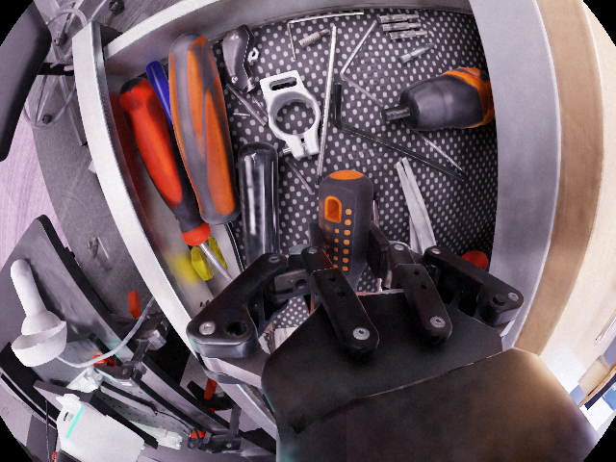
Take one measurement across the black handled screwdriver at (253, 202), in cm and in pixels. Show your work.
Actual span ≈ 2.2 cm
Endpoints: (240, 203), (278, 202)
Span in pixels = √((278 - 240)² + (203 - 202)²) = 38 px
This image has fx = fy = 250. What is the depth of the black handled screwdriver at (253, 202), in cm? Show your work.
Depth = focal length × actual span / span in pixels = 250 × 2.2 / 38 = 14.5 cm
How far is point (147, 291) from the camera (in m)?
1.082
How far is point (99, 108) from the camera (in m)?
0.080
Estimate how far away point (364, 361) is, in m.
0.063
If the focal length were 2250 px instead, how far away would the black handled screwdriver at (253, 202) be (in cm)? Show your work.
Depth = focal length × actual span / span in pixels = 2250 × 2.2 / 38 = 130.3 cm
